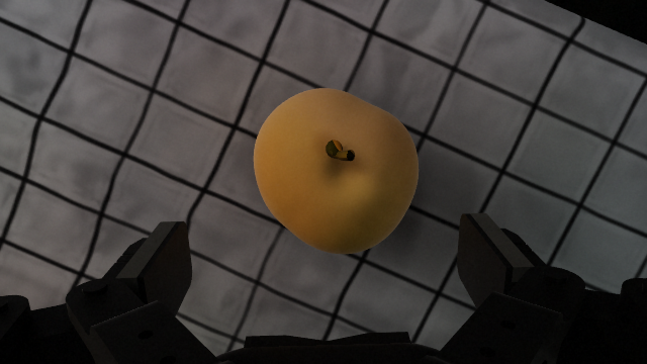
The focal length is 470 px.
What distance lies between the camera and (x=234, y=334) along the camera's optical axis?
0.28 metres

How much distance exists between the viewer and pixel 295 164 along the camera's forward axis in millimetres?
189

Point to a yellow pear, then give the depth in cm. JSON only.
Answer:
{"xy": [313, 157], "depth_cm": 18.7}

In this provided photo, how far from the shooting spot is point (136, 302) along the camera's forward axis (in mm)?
99

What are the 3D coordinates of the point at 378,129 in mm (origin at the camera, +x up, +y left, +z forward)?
(21, -23, 194)

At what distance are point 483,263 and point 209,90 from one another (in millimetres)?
181

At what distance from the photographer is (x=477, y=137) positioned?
0.26 m

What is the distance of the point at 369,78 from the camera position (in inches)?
10.00

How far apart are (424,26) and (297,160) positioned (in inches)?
4.50

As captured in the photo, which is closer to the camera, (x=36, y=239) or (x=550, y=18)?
(x=550, y=18)

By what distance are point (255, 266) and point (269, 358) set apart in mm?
189

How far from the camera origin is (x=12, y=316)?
0.10m

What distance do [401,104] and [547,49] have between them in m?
0.08

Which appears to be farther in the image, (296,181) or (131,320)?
(296,181)

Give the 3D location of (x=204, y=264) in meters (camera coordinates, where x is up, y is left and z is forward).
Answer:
(-0.047, 0.068, 0.269)

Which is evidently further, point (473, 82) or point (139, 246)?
point (473, 82)

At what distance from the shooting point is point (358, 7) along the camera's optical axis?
249 millimetres

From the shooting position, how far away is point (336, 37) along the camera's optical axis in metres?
0.25
